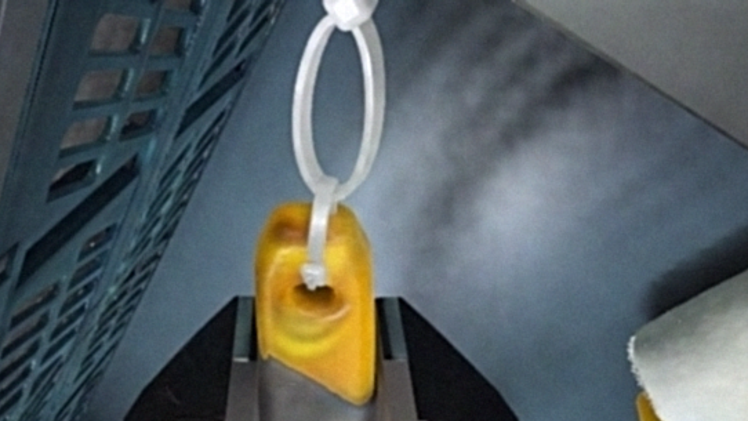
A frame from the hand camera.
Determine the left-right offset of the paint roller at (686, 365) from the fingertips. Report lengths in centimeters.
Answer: right: 9.1 cm
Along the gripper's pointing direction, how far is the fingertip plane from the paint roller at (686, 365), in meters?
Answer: 0.016 m
